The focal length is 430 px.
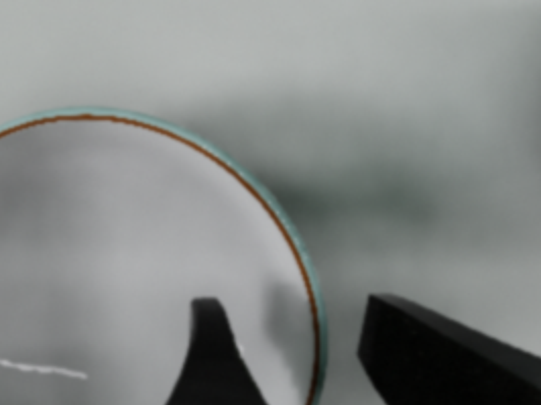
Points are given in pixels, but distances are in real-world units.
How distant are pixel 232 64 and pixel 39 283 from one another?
103mm

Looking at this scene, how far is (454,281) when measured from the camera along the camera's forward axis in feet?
0.540

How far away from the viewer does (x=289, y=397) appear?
4.96 inches

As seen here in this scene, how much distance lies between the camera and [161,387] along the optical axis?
14.7 cm

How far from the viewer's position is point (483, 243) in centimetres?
16.4

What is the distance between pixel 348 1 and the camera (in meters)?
0.150

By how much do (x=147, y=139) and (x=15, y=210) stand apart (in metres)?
0.057

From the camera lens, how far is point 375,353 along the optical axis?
12.9 centimetres

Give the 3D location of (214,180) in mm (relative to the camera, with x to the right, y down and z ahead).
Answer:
(-18, -6, 125)

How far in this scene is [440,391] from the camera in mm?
109

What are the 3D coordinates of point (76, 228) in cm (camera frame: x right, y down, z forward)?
(-7.0, 0.9, 14.0)

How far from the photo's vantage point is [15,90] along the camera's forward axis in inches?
5.42

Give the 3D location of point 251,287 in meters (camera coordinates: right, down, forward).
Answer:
(-0.009, 0.027, 0.140)

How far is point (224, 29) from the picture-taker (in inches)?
5.75
